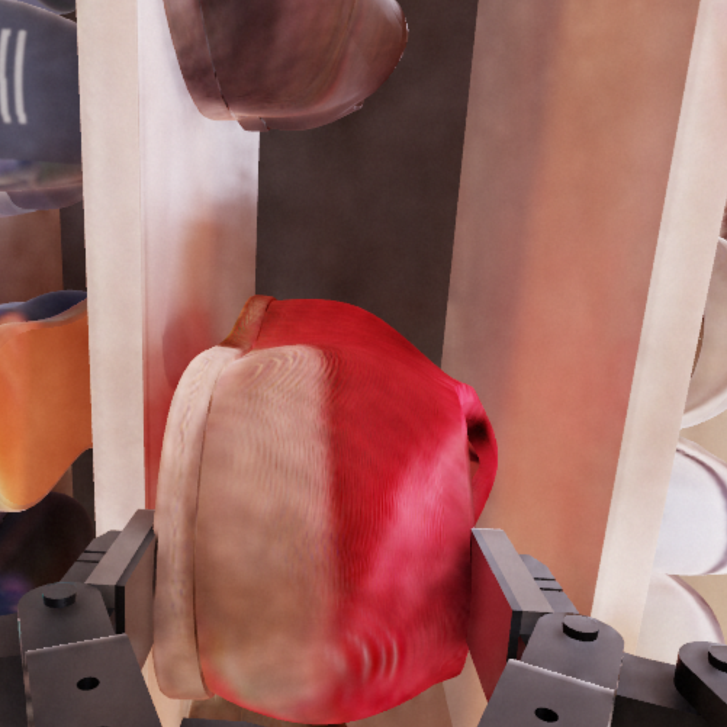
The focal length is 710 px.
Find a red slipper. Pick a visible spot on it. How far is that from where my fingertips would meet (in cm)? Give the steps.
Where the fingertips would meet: at (316, 565), depth ~ 15.0 cm
Red slipper: at (285, 600), depth ~ 13.1 cm
Ahead = object depth - fingertip depth = 13.1 - 15.0 = -1.9 cm
Right of the fingertips ~ -0.6 cm
Down from the fingertips ~ 0.2 cm
Total distance = sqrt(ahead**2 + right**2 + down**2) = sqrt((-1.9)**2 + (-0.6)**2 + 0.2**2) = 2.0 cm
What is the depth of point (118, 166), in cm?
20.6
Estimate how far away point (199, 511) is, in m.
0.14
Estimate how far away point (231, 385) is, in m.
0.15
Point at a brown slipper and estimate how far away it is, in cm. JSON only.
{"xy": [270, 51], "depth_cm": 23.9}
